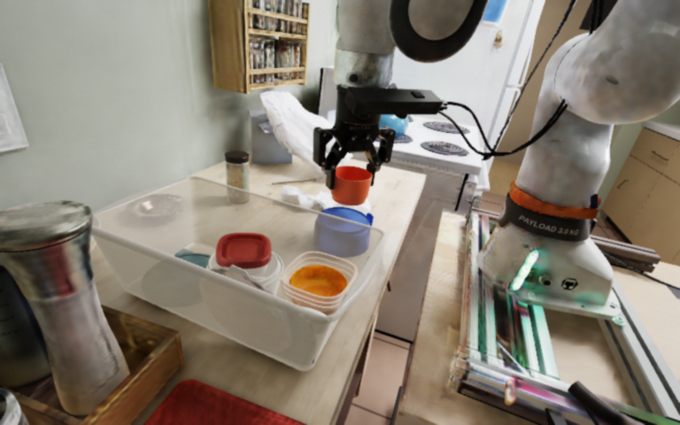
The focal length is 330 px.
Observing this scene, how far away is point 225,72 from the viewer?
80.1 cm

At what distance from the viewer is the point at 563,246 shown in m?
0.507

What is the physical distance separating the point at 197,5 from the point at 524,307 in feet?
2.869

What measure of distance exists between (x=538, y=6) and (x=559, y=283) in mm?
1750

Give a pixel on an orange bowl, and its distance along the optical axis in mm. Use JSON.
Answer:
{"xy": [356, 190], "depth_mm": 565}

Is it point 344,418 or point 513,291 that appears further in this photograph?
point 344,418

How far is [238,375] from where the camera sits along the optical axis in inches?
14.18

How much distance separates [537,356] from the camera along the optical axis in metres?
0.447

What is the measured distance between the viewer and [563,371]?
0.473 m

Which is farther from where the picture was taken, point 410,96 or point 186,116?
point 186,116

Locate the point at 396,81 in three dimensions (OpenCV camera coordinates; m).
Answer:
(0.345, -0.806, 2.033)

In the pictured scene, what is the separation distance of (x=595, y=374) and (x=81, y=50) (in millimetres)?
922

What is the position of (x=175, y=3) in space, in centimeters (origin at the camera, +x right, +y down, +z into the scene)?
(-33.4, -42.4, 67.4)

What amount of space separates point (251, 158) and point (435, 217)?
2.360ft

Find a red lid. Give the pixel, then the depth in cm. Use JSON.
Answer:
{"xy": [236, 253], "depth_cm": 40.7}

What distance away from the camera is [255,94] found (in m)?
1.015

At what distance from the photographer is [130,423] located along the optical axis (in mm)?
303

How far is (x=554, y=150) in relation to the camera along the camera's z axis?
0.478 m

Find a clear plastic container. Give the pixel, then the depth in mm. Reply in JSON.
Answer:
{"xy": [197, 202], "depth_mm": 547}

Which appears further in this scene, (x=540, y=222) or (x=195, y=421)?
(x=540, y=222)

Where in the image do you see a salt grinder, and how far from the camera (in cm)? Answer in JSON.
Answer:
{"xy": [73, 365], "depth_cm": 27.9}
